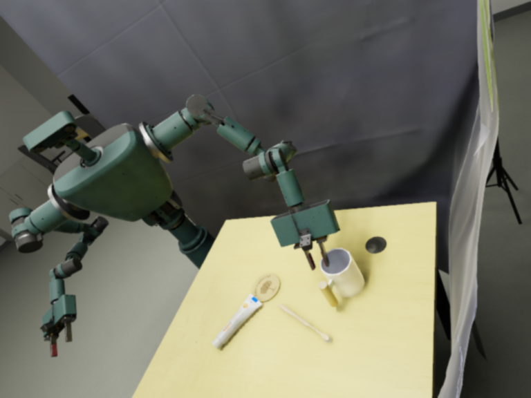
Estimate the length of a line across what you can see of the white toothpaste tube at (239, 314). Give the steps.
Physical span ≈ 15.3 cm
Opposite edges: (218, 338), (256, 298)
Apparent span = √((256 − 218)² + (338 − 298)²) = 55 px
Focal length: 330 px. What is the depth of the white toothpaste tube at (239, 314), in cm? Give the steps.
Depth = focal length × physical span ÷ apparent span = 330 × 15.3 ÷ 55 = 91.8 cm
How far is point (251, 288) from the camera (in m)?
1.04
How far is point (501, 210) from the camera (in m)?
1.62
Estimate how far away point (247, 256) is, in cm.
115.3
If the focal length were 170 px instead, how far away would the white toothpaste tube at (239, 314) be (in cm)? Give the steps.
Depth = focal length × physical span ÷ apparent span = 170 × 15.3 ÷ 55 = 47.3 cm
